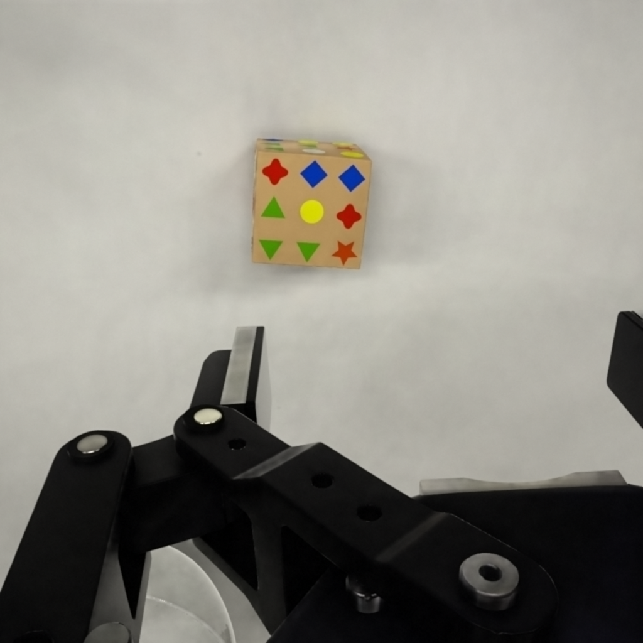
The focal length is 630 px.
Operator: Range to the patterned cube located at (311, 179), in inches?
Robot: Approximately 11.4 inches.
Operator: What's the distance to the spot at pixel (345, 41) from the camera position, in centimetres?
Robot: Approximately 31.9 centimetres.
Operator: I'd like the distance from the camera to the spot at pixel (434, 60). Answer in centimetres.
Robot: Approximately 32.7 centimetres.
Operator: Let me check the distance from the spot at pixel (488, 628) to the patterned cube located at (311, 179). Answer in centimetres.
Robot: Approximately 24.8 centimetres.
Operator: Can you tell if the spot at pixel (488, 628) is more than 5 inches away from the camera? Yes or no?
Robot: No.
